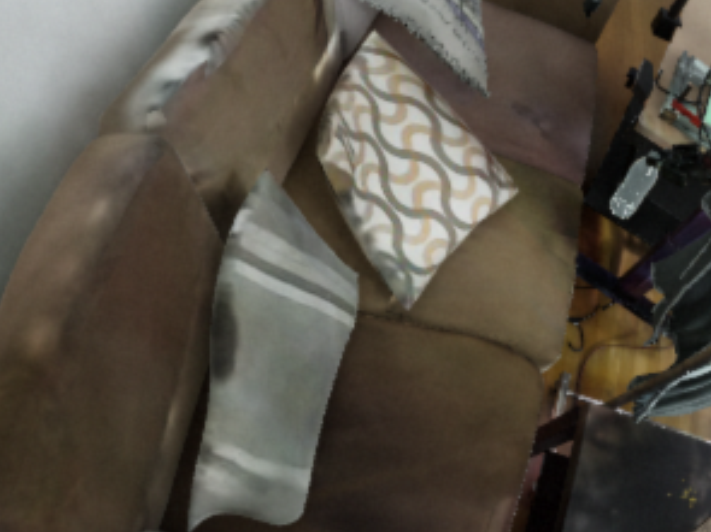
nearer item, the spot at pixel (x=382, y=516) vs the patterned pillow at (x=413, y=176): The spot at pixel (x=382, y=516)
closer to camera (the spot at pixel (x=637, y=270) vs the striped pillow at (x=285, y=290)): The striped pillow at (x=285, y=290)
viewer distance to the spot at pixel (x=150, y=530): 84 cm
